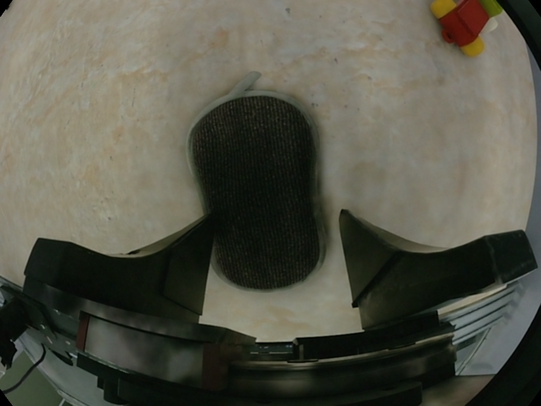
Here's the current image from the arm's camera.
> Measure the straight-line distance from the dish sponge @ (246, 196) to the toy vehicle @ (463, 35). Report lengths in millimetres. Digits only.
246
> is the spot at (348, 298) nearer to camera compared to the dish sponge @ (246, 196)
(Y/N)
N
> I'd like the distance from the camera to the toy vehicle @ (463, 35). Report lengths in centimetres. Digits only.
11
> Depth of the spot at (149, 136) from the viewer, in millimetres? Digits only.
155
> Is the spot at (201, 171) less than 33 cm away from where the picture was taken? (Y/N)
Y
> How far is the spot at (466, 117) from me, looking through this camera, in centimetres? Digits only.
15
